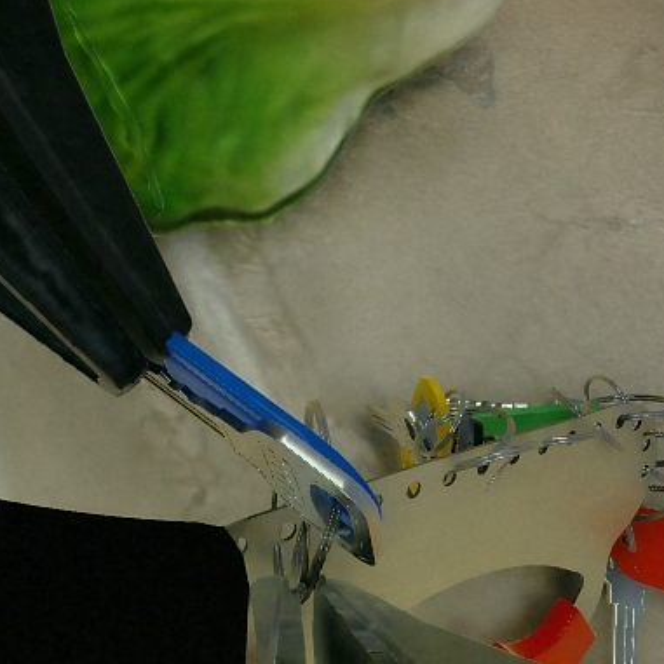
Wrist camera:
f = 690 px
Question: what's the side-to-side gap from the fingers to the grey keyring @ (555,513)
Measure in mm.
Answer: 64 to the right

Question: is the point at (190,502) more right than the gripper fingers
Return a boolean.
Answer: False

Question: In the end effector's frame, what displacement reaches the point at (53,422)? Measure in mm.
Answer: 75 to the left; 51 down; 105 forward

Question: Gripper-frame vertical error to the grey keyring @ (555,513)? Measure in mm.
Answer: 36 down

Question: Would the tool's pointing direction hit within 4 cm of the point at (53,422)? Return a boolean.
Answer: False

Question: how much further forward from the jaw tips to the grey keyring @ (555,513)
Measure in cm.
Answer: 4.8

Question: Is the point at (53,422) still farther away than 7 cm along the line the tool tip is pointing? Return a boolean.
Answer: True

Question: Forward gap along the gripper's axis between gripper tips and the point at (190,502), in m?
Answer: 0.085

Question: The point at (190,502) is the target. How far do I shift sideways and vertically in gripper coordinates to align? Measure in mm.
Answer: 29 to the left; 66 down

